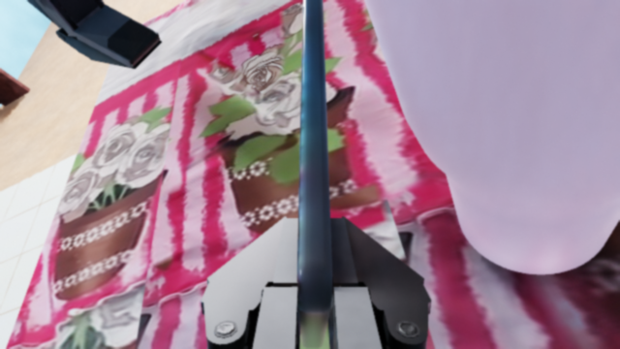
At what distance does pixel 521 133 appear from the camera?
78 mm

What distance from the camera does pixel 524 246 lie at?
0.479 feet

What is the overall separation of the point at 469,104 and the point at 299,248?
2.04 inches

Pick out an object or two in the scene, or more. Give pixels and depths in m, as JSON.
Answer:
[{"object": "black smartphone", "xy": [309, 302], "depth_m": 0.086}]

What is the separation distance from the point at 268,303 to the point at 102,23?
0.210 m

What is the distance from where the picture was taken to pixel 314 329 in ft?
0.350

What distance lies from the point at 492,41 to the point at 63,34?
243 millimetres

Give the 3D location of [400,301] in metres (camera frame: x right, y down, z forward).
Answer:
(0.020, 0.029, 0.081)

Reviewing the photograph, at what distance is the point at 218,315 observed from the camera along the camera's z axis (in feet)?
0.251

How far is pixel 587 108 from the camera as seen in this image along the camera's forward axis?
6.7 cm

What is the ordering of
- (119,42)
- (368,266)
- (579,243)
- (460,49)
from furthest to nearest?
1. (119,42)
2. (579,243)
3. (368,266)
4. (460,49)

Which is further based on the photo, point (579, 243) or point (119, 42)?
point (119, 42)

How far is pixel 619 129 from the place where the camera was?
0.232ft

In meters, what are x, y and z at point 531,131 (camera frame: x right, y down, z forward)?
(0.047, -0.009, 0.076)

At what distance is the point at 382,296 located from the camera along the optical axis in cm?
8.3

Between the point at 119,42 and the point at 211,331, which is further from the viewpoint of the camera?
the point at 119,42

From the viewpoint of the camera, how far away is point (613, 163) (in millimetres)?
80

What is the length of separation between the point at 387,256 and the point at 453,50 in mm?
56
